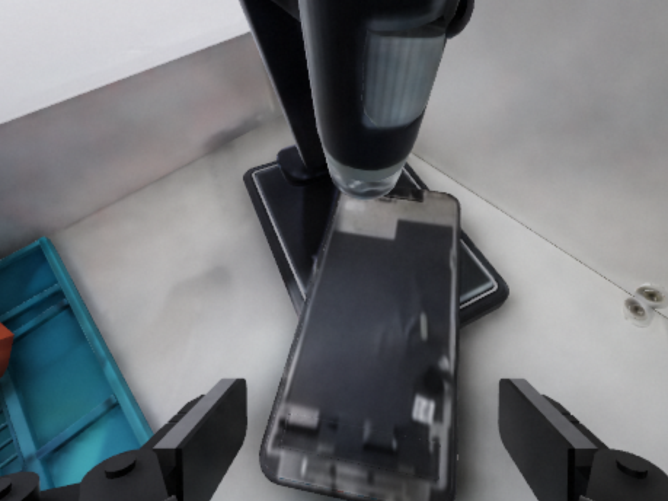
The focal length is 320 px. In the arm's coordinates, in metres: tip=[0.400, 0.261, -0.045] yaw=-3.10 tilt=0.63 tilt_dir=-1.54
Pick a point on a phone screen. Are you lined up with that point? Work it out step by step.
Phone screen: pixel (328, 409)
Where the gripper would land if it went straight down: (372, 400)
Offset right in the picture ≈ -0.017 m
Offset up in the picture ≈ -0.003 m
Picture right, in the arm's axes = (cos(yaw), sin(yaw)) = (cos(-3.10), sin(-3.10)) = (-0.999, -0.042)
Picture up, in the arm's axes = (-sin(yaw), cos(yaw)) = (0.042, -0.999)
Move = offset right × picture right + offset up × picture up = -0.017 × (-0.999, -0.042) + (-0.003) × (0.042, -0.999) = (0.017, 0.004) m
Goal = tip + move = (0.400, 0.261) + (0.017, 0.004) = (0.417, 0.265) m
Distance to move = √(0.017² + 0.004²) = 0.017 m
Lined up (within 0.02 m)? 0.017 < 0.02, so yes
